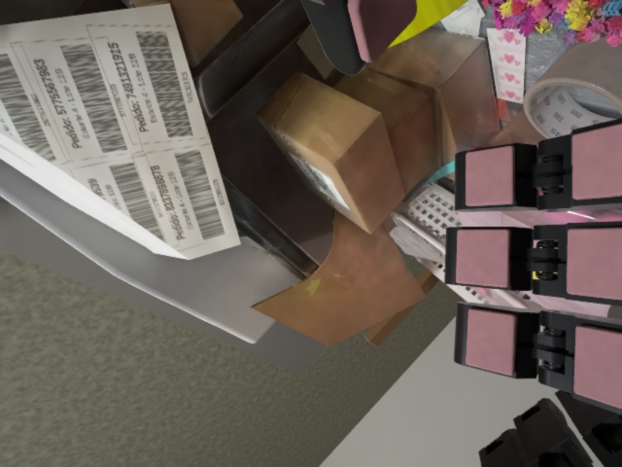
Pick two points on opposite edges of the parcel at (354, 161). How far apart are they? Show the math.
Real size ≈ 19.9 cm
Edge pixels: (280, 87), (398, 204)
Size in pixels = √((398 - 280)² + (204 - 87)²) = 166 px
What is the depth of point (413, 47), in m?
0.408
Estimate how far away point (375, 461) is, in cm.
160.7
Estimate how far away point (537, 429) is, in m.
0.242
